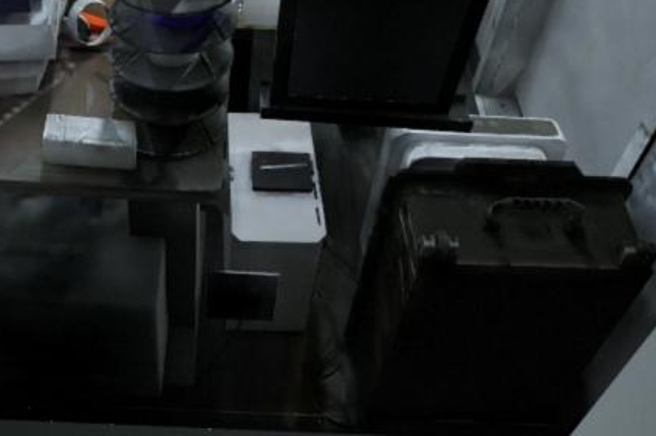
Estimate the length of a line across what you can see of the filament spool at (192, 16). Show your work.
Real size ≈ 20.1 cm
Endpoints: (113, 28), (236, 10)
Size in the image = √((236 − 113)² + (28 − 10)²) = 124 px
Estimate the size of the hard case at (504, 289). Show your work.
Real size ≈ 57.5 cm
Endpoints: (356, 287), (638, 292)
Size in the image = √((638 − 356)² + (292 − 287)²) = 282 px
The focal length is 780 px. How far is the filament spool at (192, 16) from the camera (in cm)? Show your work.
Distance from the camera = focal length × real size / size in the image = 780 × 20.1 / 124 = 126.4 cm
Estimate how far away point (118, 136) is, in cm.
125.7
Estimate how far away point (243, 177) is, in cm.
177.1
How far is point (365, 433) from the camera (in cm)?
178.8
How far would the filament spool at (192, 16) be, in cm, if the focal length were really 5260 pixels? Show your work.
Distance from the camera = focal length × real size / size in the image = 5260 × 20.1 / 124 = 852.6 cm
